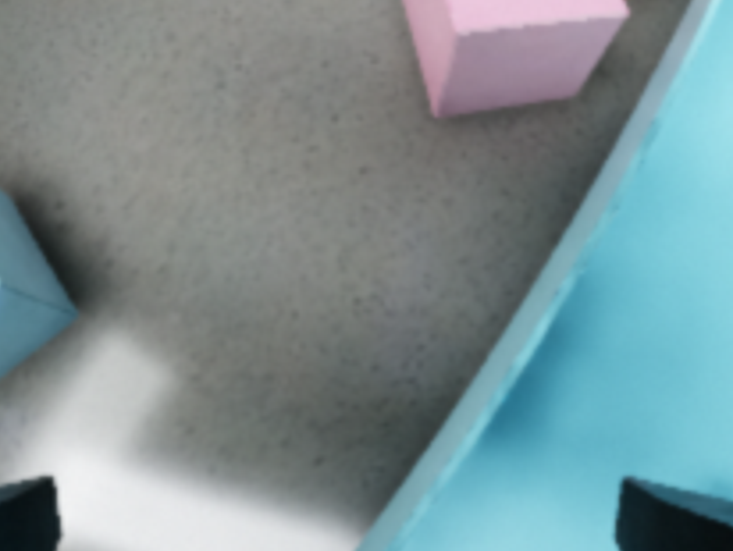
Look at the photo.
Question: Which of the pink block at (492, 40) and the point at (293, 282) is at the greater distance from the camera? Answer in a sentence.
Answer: When the pink block at (492, 40) and the point at (293, 282) are compared by camera distance, the farther is the point at (293, 282).

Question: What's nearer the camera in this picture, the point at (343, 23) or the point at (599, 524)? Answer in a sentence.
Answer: Comparing how far the point at (343, 23) and the point at (599, 524) are from the camera, the nearer is the point at (599, 524).

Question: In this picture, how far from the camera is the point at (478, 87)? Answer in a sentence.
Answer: The photo places the point at (478, 87) at a depth of 21.4 cm.

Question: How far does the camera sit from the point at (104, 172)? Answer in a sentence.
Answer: In camera coordinates, the point at (104, 172) has a depth of 22.8 cm.

